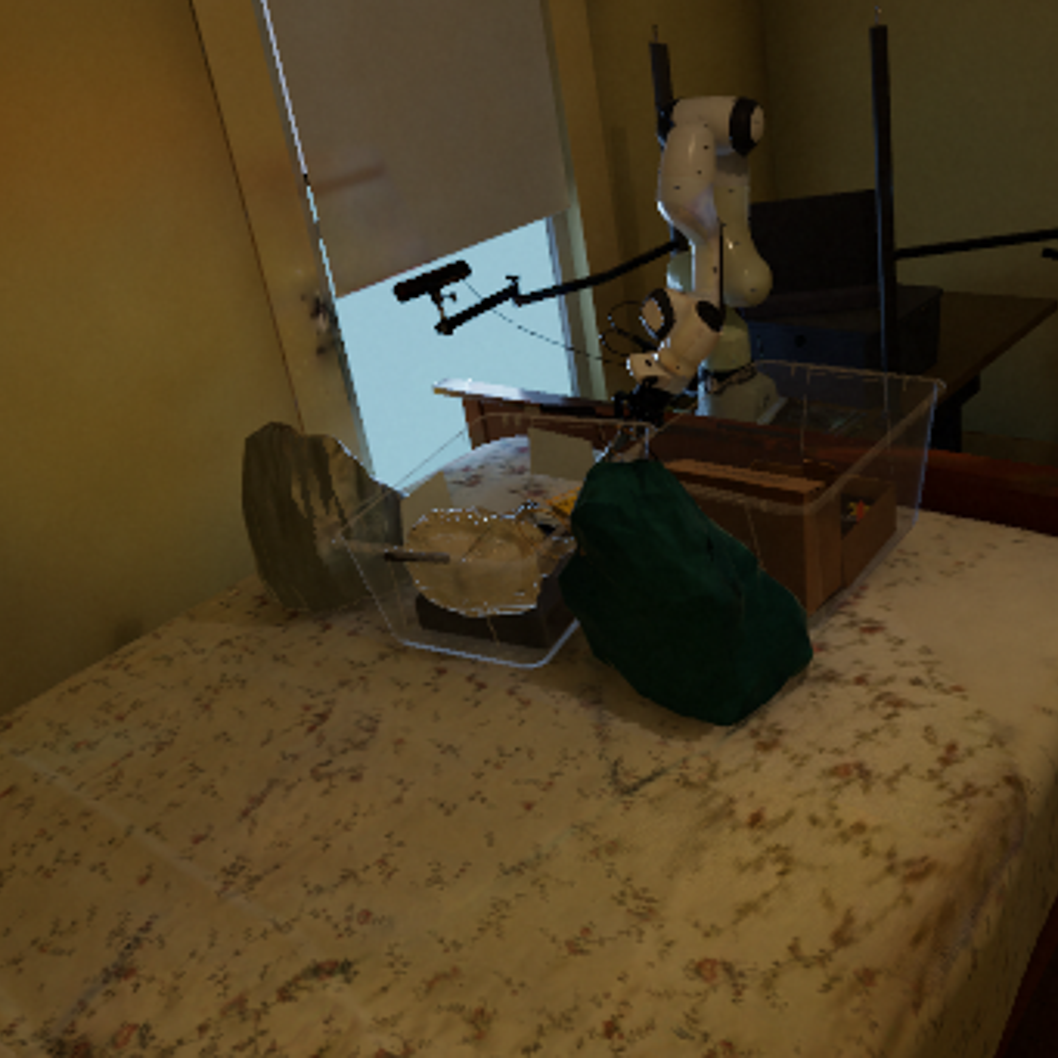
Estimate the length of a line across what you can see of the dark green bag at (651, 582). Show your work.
True size ≈ 40.4 cm
Endpoints: (574, 505), (768, 700)
Size in pixels = √((768 - 574)² + (700 - 505)²) = 275 px
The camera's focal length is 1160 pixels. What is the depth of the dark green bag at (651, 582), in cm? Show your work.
Depth = focal length · true size / size in pixels = 1160 · 40.4 / 275 = 170.4 cm
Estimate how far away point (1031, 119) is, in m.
3.287
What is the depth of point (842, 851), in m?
1.426
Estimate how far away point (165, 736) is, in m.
1.910
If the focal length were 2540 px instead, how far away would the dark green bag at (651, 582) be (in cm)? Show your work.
Depth = focal length · true size / size in pixels = 2540 · 40.4 / 275 = 373.1 cm
